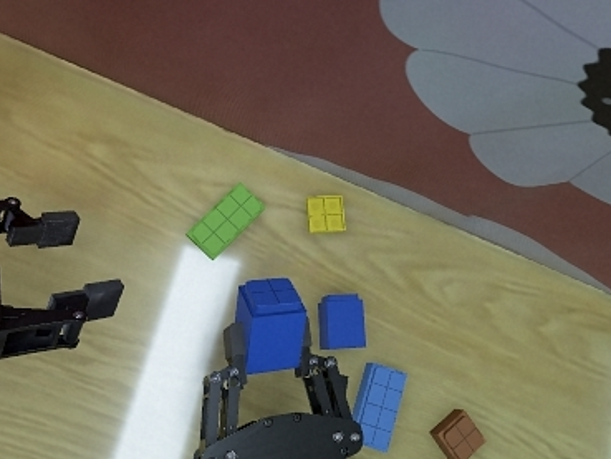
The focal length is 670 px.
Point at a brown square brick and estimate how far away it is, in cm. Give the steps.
Position in the image: (454, 436)
Endpoints: (440, 450), (475, 424)
Size in the image = sqrt((475 - 440)^2 + (450 - 424)^2) = 44 px
Physical size: about 3.7 cm
Depth = focal length * physical size / size in the image = 670 * 3.7 / 44 = 56.3 cm
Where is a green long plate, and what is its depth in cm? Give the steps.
Position in the image: (209, 239)
Endpoints: (198, 248), (253, 194)
Size in the image = sqrt((253 - 198)^2 + (248 - 194)^2) = 77 px
Physical size: about 6.3 cm
Depth = focal length * physical size / size in the image = 670 * 6.3 / 77 = 54.8 cm
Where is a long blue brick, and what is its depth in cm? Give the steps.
Position in the image: (386, 388)
Endpoints: (366, 445), (386, 366)
Size in the image = sqrt((386 - 366)^2 + (445 - 366)^2) = 81 px
Physical size: about 6.3 cm
Depth = focal length * physical size / size in the image = 670 * 6.3 / 81 = 52.1 cm
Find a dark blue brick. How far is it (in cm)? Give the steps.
Position in the image: (275, 350)
Endpoints: (265, 278), (278, 370)
Size in the image = sqrt((278 - 265)^2 + (370 - 278)^2) = 93 px
Physical size: about 5.2 cm
Depth = focal length * physical size / size in the image = 670 * 5.2 / 93 = 37.5 cm
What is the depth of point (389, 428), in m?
0.541
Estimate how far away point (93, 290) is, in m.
0.320
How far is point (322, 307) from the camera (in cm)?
56.0
